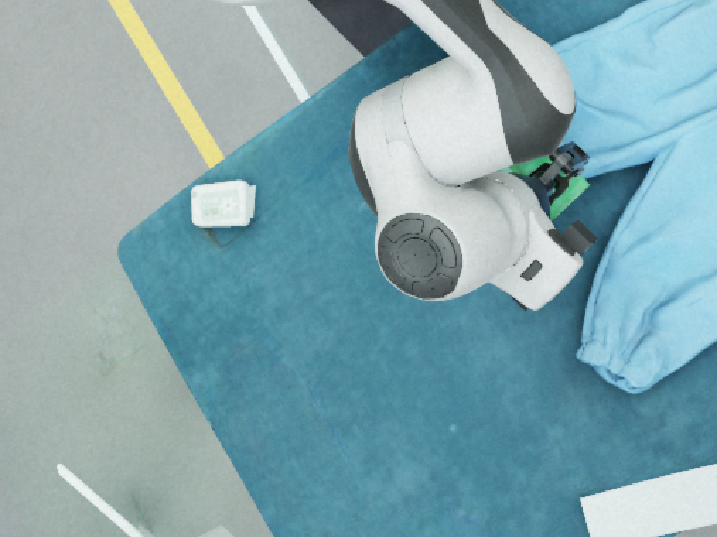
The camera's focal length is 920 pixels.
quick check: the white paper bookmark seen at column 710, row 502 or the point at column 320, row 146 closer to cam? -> The white paper bookmark seen at column 710, row 502 is the nearer one.
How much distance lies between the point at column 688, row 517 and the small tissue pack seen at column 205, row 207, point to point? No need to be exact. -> Around 71 centimeters, point to point.
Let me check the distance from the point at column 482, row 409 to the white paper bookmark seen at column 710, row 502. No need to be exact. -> I'd say 28 centimeters.
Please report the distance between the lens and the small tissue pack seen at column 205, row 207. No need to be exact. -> About 121 centimeters from the camera.
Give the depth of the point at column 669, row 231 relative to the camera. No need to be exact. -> Maybe 104 centimeters.
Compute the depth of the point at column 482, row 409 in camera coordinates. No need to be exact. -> It's roughly 111 centimeters from the lens.
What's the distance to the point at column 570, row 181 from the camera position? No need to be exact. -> It's 95 centimeters away.
